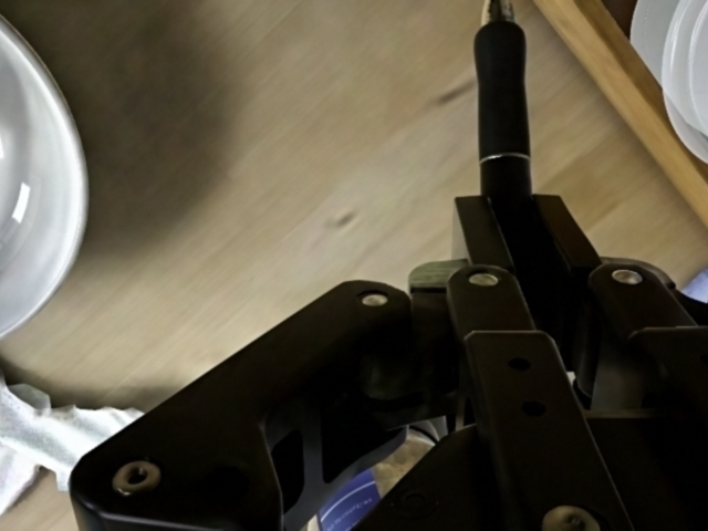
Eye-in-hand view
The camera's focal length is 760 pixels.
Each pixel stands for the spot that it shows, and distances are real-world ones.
distance from pixel column 45, row 445 to pixel column 231, row 62 - 184 mm
pixel column 404, row 295 vs pixel column 146, row 455 nearer camera - pixel column 146, row 455
extra camera distance pixel column 401, row 134 compared to pixel column 277, row 347 - 213 mm
pixel column 231, row 62 distance from lens - 294 mm
